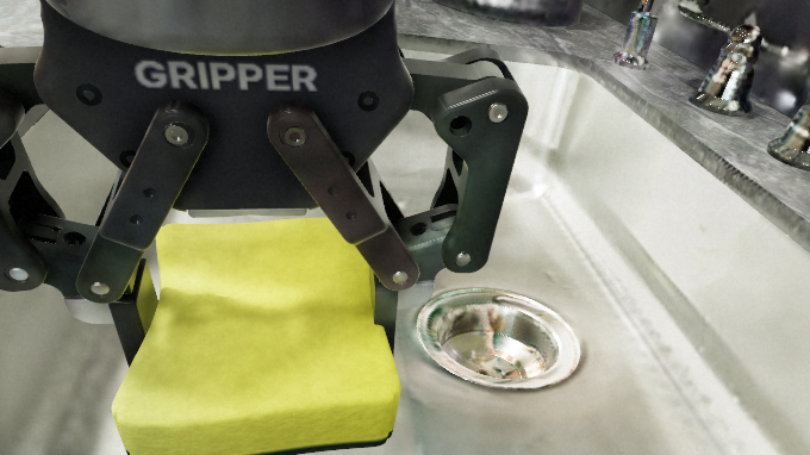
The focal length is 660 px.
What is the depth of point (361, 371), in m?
0.194
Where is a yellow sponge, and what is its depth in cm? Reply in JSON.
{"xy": [269, 306], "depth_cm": 21.0}
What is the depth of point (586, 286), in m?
0.522
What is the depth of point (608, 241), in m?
0.536
